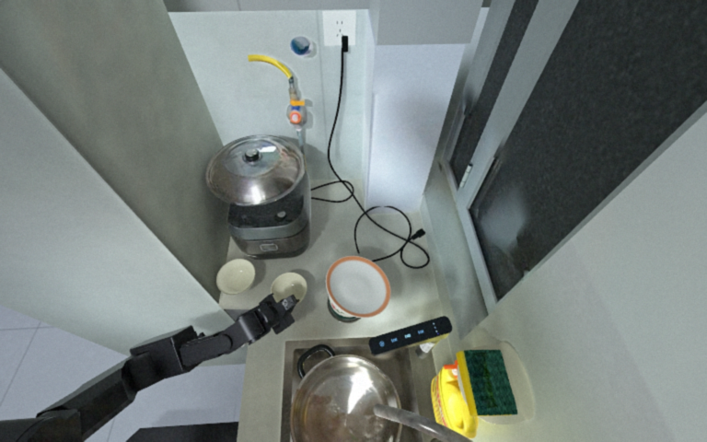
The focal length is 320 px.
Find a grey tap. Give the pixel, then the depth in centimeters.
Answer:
[402,416], 57.9 centimeters

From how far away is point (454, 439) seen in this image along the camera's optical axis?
21.25 inches

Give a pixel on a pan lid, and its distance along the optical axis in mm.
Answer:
[267, 179], 942 mm

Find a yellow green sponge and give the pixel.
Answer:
(496, 396)

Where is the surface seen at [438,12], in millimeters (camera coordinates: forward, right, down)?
(688, 180, -442)

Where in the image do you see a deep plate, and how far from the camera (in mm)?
(346, 282), 952 mm

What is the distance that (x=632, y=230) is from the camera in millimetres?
355

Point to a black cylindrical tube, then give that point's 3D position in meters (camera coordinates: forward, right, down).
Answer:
(440, 329), at (0.744, 0.199, 0.248)

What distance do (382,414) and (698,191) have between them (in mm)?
588

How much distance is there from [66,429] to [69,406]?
59mm

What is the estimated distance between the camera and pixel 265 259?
1127mm

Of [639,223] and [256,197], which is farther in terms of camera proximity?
[256,197]

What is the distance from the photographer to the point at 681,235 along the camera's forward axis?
1.001ft

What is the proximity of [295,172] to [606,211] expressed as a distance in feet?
2.54

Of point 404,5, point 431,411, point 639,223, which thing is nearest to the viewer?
point 639,223

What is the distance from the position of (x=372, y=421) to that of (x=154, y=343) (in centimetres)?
65.6

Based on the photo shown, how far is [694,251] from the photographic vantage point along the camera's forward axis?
0.29 meters

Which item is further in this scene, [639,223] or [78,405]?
[78,405]

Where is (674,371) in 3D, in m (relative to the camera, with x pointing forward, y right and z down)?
(0.318, 0.314, 0.147)

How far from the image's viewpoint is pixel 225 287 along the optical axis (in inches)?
41.41

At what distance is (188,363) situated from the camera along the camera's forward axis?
0.82 m

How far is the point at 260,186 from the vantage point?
36.62 inches
